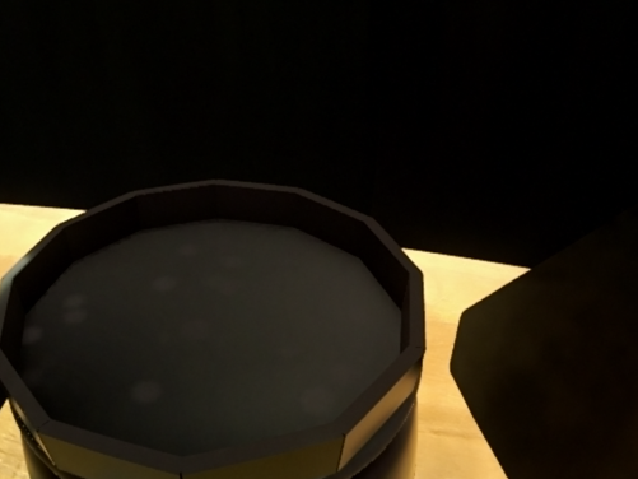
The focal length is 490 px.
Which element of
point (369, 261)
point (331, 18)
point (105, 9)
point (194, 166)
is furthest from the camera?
point (194, 166)

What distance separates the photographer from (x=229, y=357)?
0.060 meters

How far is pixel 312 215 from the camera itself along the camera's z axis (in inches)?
3.36

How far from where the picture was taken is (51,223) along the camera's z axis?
1.086 ft

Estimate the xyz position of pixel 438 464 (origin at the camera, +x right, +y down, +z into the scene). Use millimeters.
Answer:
(53, 93, 186)

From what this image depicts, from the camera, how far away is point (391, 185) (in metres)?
0.634

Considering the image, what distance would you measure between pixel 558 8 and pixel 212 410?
56.4 centimetres

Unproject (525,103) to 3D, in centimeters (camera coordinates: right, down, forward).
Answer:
(24.1, -16.0, 52.0)

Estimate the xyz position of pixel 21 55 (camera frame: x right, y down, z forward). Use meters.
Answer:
(-0.390, -0.261, 0.537)

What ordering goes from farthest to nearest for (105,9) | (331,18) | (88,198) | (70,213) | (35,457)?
1. (88,198)
2. (105,9)
3. (331,18)
4. (70,213)
5. (35,457)

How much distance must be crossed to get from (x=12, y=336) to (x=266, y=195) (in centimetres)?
4.9

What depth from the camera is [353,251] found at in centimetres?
8.2

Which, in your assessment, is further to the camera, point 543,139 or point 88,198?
point 88,198

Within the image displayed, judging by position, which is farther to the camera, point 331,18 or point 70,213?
point 331,18

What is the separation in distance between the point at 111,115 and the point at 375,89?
34.3 centimetres

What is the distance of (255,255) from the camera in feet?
0.267

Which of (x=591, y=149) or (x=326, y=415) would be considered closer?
(x=326, y=415)

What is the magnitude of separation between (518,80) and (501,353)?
531 millimetres

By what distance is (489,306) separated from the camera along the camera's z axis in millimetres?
66

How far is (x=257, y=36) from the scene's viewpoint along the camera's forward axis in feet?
1.579

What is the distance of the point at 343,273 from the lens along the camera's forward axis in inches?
3.10

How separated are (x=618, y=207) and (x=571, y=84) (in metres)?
0.177

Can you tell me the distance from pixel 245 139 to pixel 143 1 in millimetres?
206
